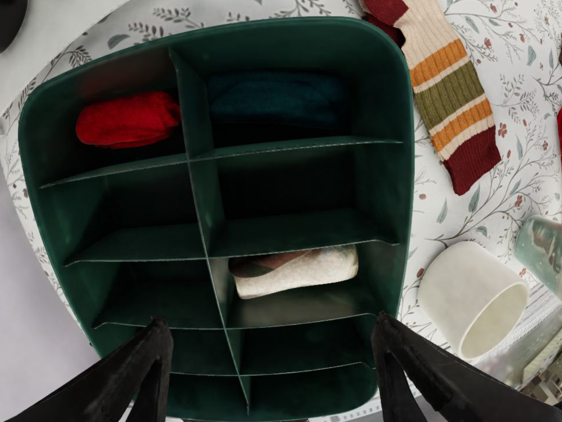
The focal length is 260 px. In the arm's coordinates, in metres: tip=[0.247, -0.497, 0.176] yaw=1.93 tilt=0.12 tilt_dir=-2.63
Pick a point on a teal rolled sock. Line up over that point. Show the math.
Teal rolled sock: at (325, 90)
Where the gripper would land: (269, 217)
Error right in the image ≈ 0.037 m
Error up in the image ≈ 0.099 m
Image right, in the arm's axes = (cos(yaw), sin(yaw)) = (cos(1.93), sin(1.93)) = (-0.352, 0.936)
Image up, in the arm's axes = (-sin(yaw), cos(yaw)) = (-0.936, -0.352)
Move = error right × image right + error up × image up = 0.037 × (-0.352, 0.936) + 0.099 × (-0.936, -0.352) = (-0.106, 0.000) m
New position = tip + move = (0.247, -0.497) + (-0.106, 0.000) = (0.141, -0.497) m
Distance to move = √((-0.106)² + 0.000²) = 0.106 m
Lined up before moving (within 0.02 m)? 0.106 ≥ 0.02, so no
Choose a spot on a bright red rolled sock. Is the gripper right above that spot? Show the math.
Bright red rolled sock: at (116, 129)
Where the gripper would land: (269, 217)
Error right in the image ≈ -0.101 m
Error up in the image ≈ 0.078 m
Image right, in the arm's axes = (cos(yaw), sin(yaw)) = (cos(1.93), sin(1.93)) = (-0.352, 0.936)
Image up, in the arm's axes = (-sin(yaw), cos(yaw)) = (-0.936, -0.352)
Move = error right × image right + error up × image up = -0.101 × (-0.352, 0.936) + 0.078 × (-0.936, -0.352) = (-0.037, -0.122) m
New position = tip + move = (0.247, -0.497) + (-0.037, -0.122) = (0.210, -0.619) m
Distance to move = √((-0.037)² + (-0.122)²) = 0.127 m
Lined up (within 0.02 m)? 0.127 ≥ 0.02, so no
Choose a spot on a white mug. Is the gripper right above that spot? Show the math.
White mug: at (494, 302)
Where the gripper would land: (269, 217)
Error right in the image ≈ 0.251 m
Error up in the image ≈ -0.093 m
Image right, in the arm's axes = (cos(yaw), sin(yaw)) = (cos(1.93), sin(1.93)) = (-0.352, 0.936)
Image up, in the arm's axes = (-sin(yaw), cos(yaw)) = (-0.936, -0.352)
Move = error right × image right + error up × image up = 0.251 × (-0.352, 0.936) + (-0.093) × (-0.936, -0.352) = (-0.001, 0.268) m
New position = tip + move = (0.247, -0.497) + (-0.001, 0.268) = (0.246, -0.229) m
Distance to move = √((-0.001)² + 0.268²) = 0.268 m
Lined up (within 0.02 m)? 0.268 ≥ 0.02, so no
